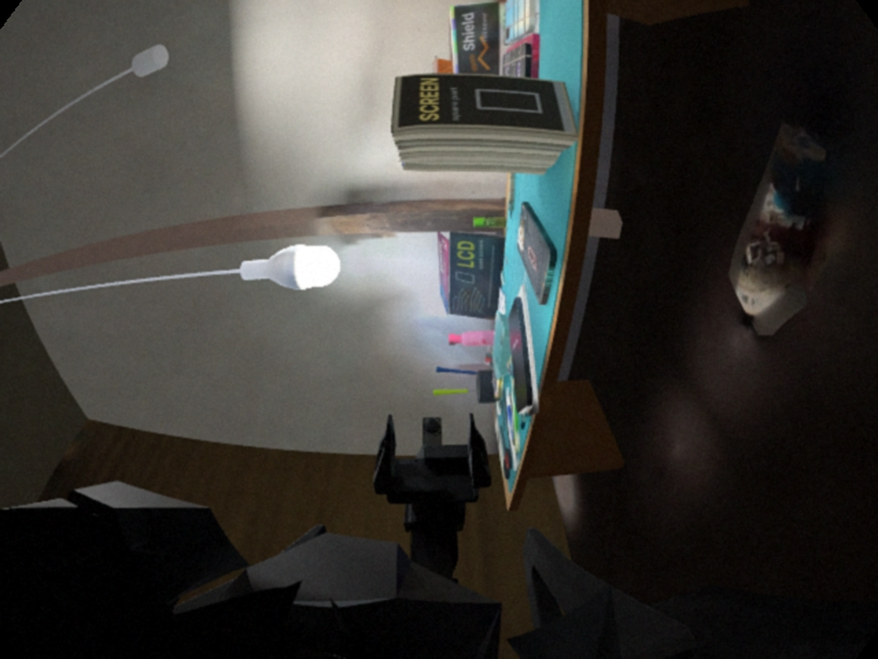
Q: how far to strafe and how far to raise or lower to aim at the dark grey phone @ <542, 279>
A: right 121 millimeters, up 58 millimeters
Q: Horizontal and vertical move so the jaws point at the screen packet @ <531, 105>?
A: right 88 millimeters, up 230 millimeters
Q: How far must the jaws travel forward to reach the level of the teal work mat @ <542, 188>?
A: 335 millimeters
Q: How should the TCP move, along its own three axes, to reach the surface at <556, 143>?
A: right 112 millimeters, up 195 millimeters, forward 231 millimeters
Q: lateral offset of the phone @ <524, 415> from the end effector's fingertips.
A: right 125 millimeters
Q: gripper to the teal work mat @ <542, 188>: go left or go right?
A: right
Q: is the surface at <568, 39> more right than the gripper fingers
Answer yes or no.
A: yes
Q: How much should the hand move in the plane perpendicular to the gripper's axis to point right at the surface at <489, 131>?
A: right 47 millimeters, up 197 millimeters
